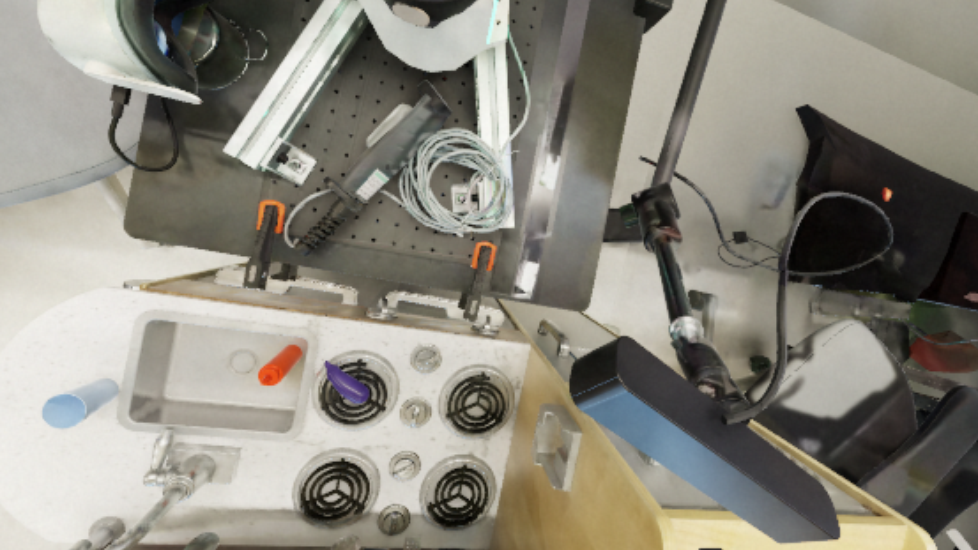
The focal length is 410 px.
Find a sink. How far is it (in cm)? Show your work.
Location: (193, 382)
Opposite edges: (210, 436), (225, 318)
Apparent size = sqrt((225 - 210)**2 + (436 - 318)**2) = 119 px
Real size ~ 18.7 cm
Distance from the camera = focal length * real size / apparent size = 410 * 18.7 / 119 = 64.4 cm
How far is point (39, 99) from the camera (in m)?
0.645
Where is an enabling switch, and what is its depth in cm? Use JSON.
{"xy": [389, 147], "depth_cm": 49.0}
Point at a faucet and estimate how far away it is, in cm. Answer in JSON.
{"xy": [131, 538], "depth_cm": 47.9}
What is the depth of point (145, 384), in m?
0.632
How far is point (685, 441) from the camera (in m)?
0.188
